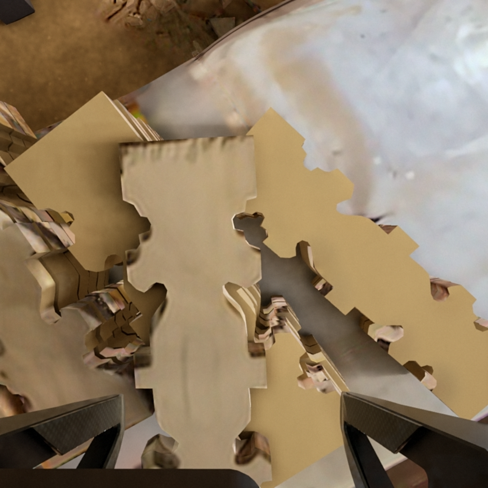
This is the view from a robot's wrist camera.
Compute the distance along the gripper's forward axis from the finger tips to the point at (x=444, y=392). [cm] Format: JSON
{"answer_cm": 8.4}

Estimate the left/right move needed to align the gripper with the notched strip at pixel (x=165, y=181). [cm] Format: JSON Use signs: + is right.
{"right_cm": -3.4}

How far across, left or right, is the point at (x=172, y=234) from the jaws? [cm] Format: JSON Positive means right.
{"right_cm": -3.1}

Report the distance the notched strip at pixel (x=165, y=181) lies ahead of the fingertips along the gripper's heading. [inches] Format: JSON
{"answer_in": 1.6}

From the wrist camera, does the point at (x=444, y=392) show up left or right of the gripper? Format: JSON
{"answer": "right"}

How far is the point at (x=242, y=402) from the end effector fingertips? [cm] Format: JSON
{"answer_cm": 4.4}

